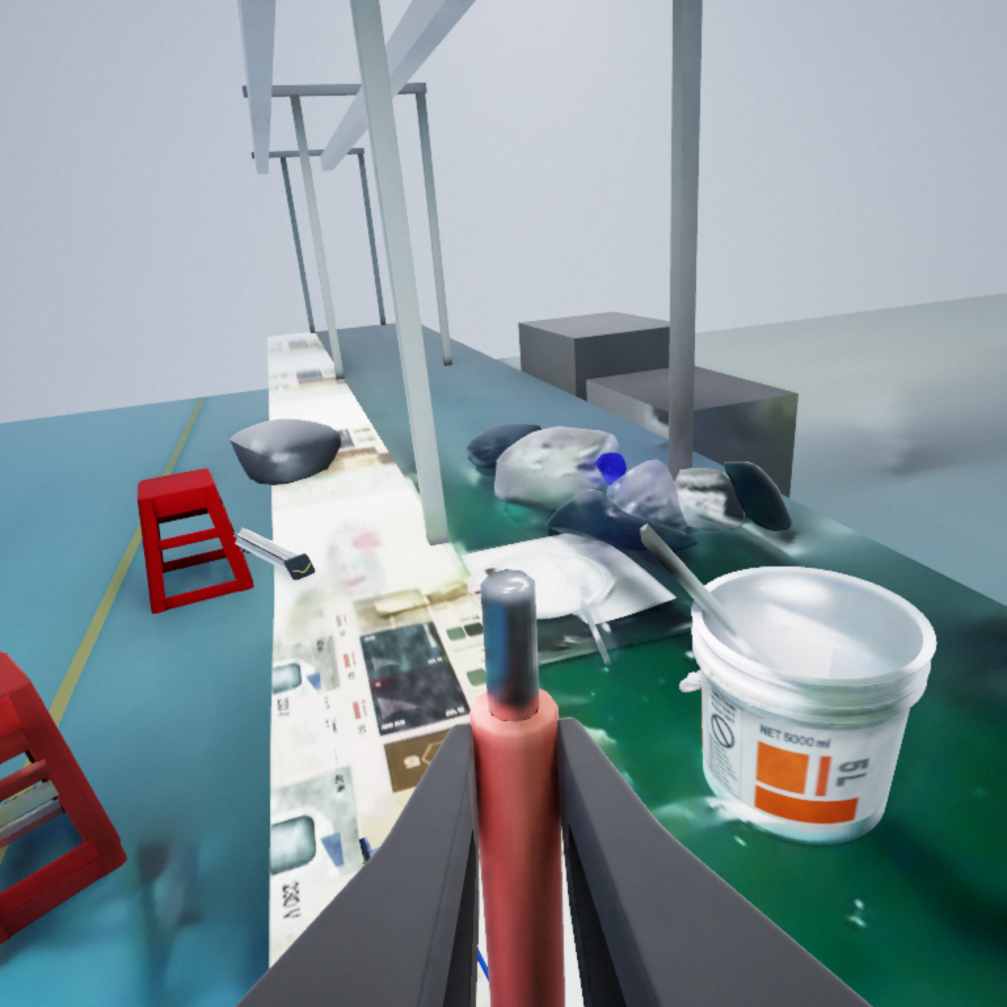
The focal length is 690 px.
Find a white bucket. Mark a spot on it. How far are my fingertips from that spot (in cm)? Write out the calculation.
Where the fingertips would meet: pixel (516, 752), depth ≈ 10.8 cm
White bucket: pixel (856, 660), depth ≈ 75.4 cm
Forward = object depth - fingertip depth = 75.4 - 10.8 = 64.6 cm
Right of the fingertips ≈ 38.6 cm
Down from the fingertips ≈ 13.3 cm
Straight-line distance = √(forward² + right² + down²) = √(64.6² + 38.6² + 13.3²) = 76.4 cm
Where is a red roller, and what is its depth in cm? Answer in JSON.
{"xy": [523, 902], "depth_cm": 10.6}
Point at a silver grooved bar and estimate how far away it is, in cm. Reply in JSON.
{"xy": [268, 548], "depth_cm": 135.2}
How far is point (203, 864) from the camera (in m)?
1.600
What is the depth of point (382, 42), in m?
1.074
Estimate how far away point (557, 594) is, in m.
1.151
